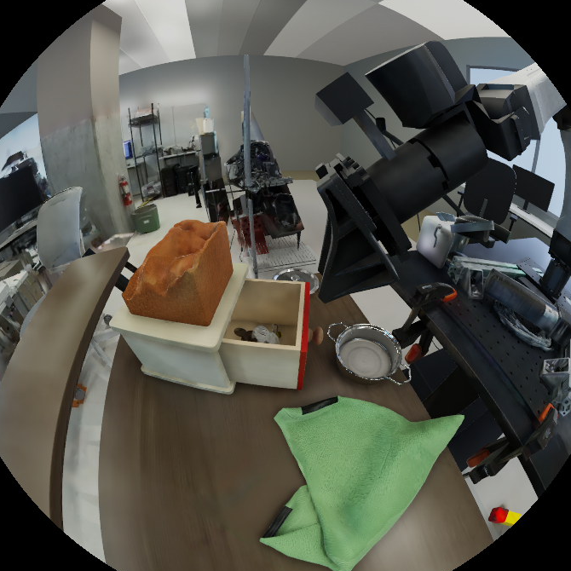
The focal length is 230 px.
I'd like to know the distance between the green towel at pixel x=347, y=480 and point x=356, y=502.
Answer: Looks like 31 millimetres.
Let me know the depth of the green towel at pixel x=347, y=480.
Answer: 181 millimetres or so.
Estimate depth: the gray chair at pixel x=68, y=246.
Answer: The camera is 784 millimetres from the gray chair at pixel x=68, y=246.
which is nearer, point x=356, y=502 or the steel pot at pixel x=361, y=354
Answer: Point x=356, y=502 is closer to the camera.
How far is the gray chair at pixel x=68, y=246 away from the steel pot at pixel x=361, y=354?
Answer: About 1330 millimetres, straight-line.
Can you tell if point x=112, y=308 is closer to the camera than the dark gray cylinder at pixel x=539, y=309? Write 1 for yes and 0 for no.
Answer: 0
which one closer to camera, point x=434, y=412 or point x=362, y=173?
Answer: The nearer one is point x=362, y=173.
